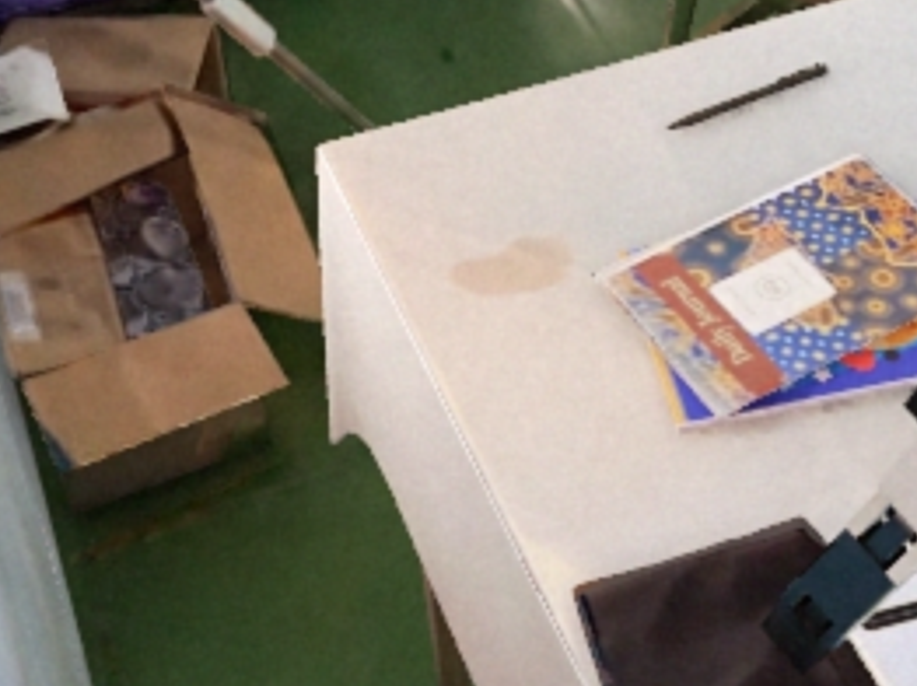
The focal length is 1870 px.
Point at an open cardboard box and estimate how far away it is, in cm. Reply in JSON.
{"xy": [215, 169], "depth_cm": 212.1}
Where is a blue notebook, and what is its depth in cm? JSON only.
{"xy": [887, 365], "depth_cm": 121.6}
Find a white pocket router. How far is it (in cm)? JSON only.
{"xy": [901, 645], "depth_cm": 105.7}
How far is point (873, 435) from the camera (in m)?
1.186
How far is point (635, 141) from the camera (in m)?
1.378
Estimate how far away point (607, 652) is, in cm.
106.9
